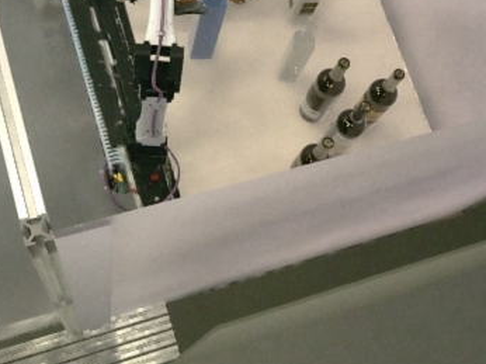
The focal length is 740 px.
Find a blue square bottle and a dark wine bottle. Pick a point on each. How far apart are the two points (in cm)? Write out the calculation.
Blue square bottle: pixel (205, 42), depth ≈ 184.4 cm
Dark wine bottle: pixel (319, 92), depth ≈ 178.1 cm
Difference across the image ≈ 30.8 cm
Depth difference = 184.4 − 178.1 = 6.3 cm
Total distance = √(difference across the image² + depth difference²) = √(30.8² + 6.3²) = 31.4 cm
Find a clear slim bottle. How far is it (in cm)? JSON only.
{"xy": [294, 61], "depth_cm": 184.5}
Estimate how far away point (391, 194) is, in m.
1.334
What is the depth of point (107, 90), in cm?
184.7
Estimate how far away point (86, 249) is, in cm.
89.9
